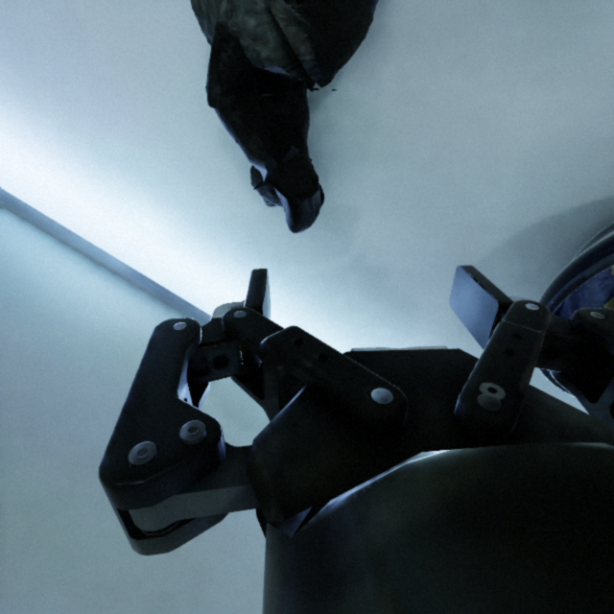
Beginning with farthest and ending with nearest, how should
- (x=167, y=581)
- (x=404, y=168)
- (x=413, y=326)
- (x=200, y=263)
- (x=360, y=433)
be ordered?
(x=200, y=263) → (x=413, y=326) → (x=167, y=581) → (x=404, y=168) → (x=360, y=433)

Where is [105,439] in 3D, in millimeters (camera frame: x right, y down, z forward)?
(-172, 113, 298)

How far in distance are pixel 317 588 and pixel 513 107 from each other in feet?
0.808

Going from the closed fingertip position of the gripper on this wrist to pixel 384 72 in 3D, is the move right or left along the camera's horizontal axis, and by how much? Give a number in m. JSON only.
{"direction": "right", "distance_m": 0.021}

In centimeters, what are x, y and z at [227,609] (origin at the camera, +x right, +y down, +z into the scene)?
(-6.7, 25.4, 29.3)

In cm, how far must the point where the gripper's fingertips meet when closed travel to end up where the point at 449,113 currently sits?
12.4

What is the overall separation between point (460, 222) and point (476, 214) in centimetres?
1.2

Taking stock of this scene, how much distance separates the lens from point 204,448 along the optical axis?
0.071 metres

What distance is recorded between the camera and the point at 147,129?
0.284 meters

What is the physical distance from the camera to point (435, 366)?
0.095 meters

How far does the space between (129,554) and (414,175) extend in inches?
14.22

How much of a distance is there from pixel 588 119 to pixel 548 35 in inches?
2.03

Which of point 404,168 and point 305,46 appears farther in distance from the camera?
point 404,168

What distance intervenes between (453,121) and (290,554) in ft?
0.789

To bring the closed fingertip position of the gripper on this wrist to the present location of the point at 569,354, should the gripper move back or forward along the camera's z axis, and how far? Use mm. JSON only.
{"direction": "back", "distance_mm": 57}

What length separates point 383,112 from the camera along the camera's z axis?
22.2cm

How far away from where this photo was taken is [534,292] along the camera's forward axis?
28.9 cm

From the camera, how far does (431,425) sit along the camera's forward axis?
78 millimetres

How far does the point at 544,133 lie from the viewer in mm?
205

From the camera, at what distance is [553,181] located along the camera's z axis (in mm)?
223

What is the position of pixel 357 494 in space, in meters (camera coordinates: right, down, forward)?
(0.007, 0.025, 0.046)

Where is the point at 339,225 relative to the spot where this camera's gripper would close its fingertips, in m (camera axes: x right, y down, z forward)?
(0.003, -0.052, 0.124)

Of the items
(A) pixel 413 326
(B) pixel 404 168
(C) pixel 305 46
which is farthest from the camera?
(A) pixel 413 326

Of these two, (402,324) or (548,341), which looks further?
(402,324)

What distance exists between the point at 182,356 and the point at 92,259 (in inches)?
12.58

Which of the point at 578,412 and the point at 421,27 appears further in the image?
the point at 421,27

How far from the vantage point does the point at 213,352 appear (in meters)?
0.112
